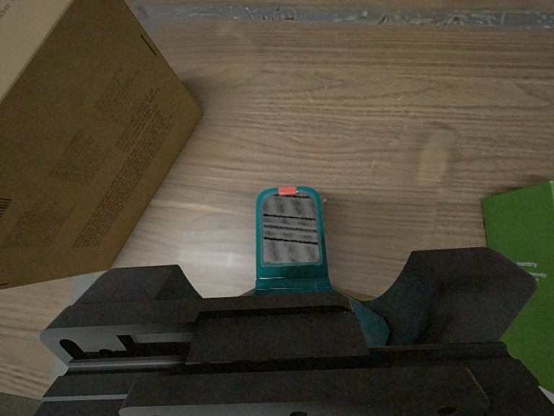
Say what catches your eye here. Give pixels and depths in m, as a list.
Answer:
- teal flip phone [280, 253]: 0.152 m

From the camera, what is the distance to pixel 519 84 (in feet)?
0.758

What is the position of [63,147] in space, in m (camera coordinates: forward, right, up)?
(0.138, -0.137, 0.039)

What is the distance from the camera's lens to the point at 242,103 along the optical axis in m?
0.249

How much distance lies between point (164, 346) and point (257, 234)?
0.112 m

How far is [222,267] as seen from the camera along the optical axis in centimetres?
22.5

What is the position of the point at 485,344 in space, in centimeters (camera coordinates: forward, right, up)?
(3.8, 3.7, -2.4)

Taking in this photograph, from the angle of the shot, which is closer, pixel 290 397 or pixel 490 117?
pixel 290 397

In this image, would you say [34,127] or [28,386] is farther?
[28,386]

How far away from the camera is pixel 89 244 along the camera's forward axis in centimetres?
19.2

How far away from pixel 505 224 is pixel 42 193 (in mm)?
364

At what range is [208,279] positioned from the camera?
224 millimetres

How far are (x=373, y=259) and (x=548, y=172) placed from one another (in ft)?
0.652

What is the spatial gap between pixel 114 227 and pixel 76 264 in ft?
0.136

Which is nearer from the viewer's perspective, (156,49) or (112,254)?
(156,49)

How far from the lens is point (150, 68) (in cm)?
16.4

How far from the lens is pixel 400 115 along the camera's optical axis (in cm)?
23.5

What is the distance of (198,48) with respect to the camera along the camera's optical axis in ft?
0.860
